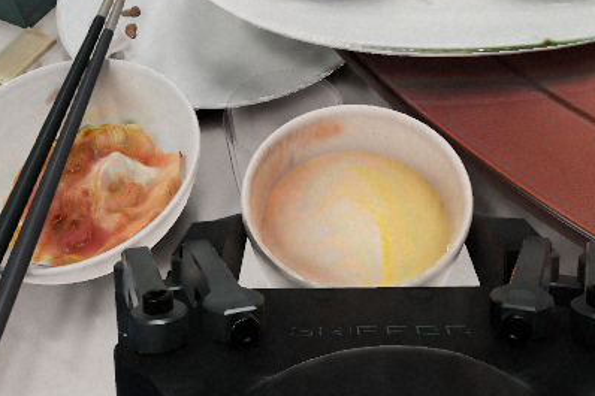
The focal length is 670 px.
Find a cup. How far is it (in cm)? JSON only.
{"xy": [347, 208], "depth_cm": 23.0}
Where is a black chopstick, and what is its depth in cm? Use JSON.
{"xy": [12, 286], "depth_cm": 25.5}
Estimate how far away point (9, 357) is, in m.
0.30
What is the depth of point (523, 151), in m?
0.30
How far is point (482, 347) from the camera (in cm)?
11.4
